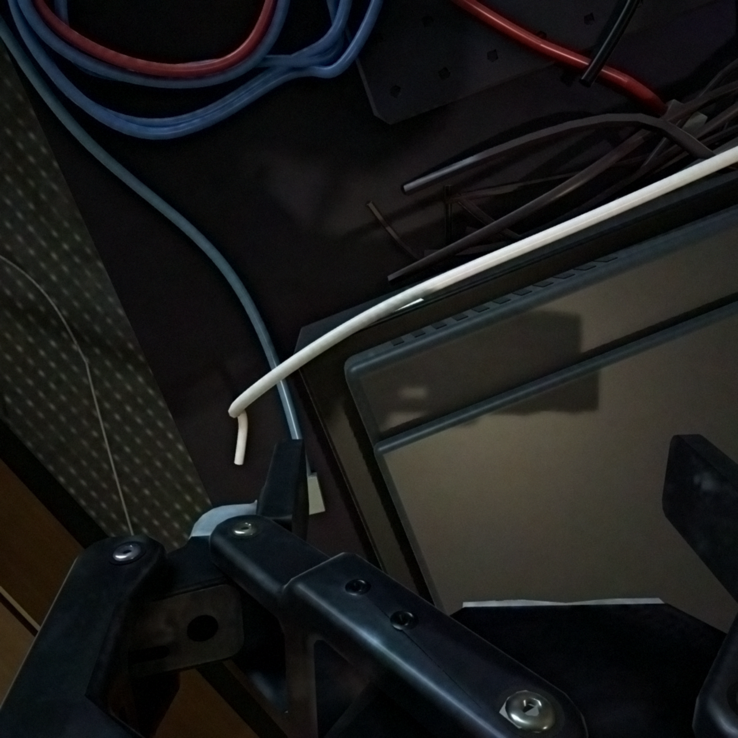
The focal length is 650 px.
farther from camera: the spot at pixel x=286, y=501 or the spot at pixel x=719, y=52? the spot at pixel x=719, y=52
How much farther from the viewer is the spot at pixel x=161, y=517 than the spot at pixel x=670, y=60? Close to 0.759 m.
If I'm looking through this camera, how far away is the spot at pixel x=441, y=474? Looks like 0.219 m.
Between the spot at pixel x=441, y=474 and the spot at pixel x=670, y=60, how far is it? About 0.265 m apart.
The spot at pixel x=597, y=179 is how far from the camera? 0.348 m, roughly.
